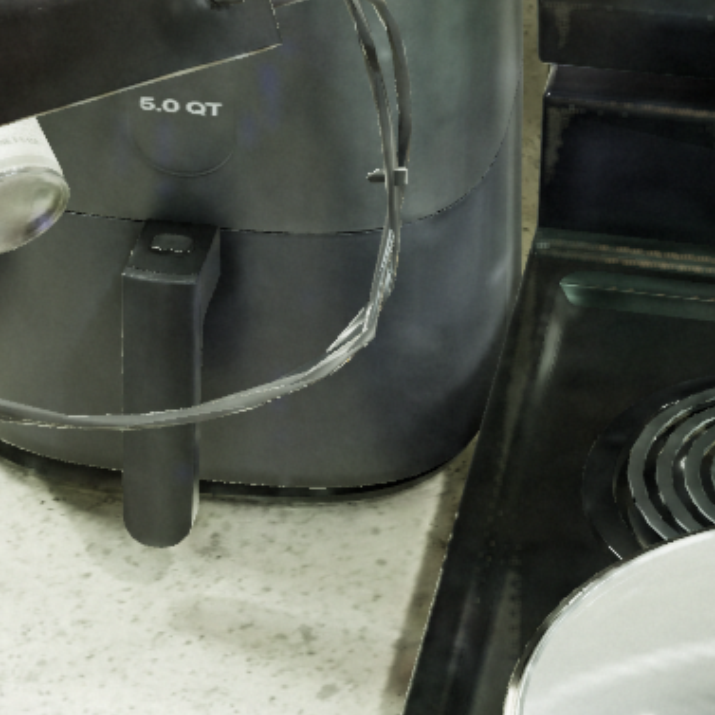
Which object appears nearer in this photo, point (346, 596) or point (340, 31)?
point (340, 31)

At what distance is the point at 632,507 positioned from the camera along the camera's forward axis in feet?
4.347

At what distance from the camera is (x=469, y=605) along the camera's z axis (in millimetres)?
1235

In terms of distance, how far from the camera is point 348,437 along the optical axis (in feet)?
4.456

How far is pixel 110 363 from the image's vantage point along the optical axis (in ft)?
4.436

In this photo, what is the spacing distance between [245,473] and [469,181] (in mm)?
176

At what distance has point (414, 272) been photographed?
1319mm

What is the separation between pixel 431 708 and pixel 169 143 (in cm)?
27.8

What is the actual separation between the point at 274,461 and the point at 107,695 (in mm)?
147

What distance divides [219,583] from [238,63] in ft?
0.815

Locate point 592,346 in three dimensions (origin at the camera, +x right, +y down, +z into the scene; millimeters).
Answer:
(113, -5, 1411)

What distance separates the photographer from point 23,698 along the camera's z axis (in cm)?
128.2

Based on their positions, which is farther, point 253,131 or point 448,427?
point 448,427

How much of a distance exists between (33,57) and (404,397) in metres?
0.404

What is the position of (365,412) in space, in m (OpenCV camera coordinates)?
(0.003, 0.025, 1.352)

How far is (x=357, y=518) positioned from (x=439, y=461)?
0.154 feet

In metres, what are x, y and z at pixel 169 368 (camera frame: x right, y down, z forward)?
(-0.082, 0.005, 1.279)

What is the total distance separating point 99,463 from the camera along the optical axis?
1.386 metres

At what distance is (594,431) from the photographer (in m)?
1.355

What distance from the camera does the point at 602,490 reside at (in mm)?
1310
